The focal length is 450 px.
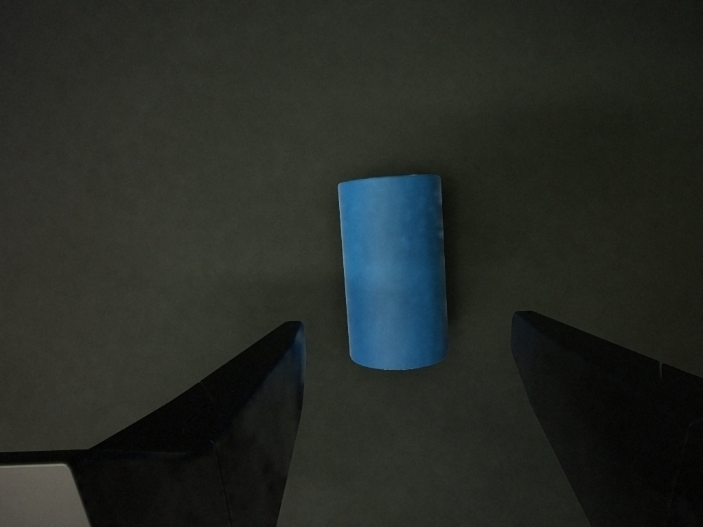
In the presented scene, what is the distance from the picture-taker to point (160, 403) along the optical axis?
0.563 ft

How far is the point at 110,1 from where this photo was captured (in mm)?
156

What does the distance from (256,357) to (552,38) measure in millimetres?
147

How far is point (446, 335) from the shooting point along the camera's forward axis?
0.468ft

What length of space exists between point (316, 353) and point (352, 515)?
0.067m

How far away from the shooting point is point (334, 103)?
15.8 centimetres

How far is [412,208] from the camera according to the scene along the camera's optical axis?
13.0 centimetres

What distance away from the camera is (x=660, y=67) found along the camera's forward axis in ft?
0.508

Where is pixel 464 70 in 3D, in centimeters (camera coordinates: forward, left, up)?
(15.6, -3.9, 6.7)

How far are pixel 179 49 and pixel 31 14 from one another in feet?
0.174

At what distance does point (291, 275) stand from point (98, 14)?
4.45 inches

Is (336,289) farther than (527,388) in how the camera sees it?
Yes

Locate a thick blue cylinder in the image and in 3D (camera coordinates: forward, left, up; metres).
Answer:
[415,287], at (0.132, -0.019, -0.007)

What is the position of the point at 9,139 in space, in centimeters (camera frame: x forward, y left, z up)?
(16.2, 12.3, 4.5)

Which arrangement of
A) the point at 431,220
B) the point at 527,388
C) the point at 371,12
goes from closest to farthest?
the point at 527,388 → the point at 431,220 → the point at 371,12

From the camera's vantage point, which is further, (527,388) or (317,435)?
(317,435)

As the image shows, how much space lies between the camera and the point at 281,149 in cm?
16.0

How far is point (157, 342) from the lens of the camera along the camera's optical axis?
6.65 inches
